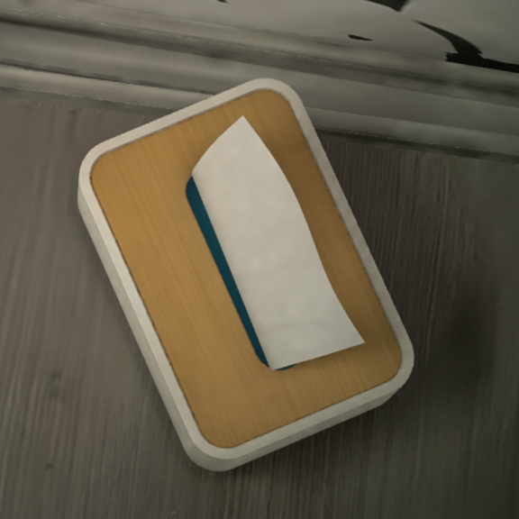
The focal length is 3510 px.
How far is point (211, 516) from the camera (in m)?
1.863
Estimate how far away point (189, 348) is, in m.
1.821
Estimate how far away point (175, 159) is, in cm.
183.9
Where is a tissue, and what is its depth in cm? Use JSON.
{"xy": [280, 285], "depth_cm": 180.3}
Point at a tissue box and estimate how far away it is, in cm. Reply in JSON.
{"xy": [109, 256], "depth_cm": 183.1}
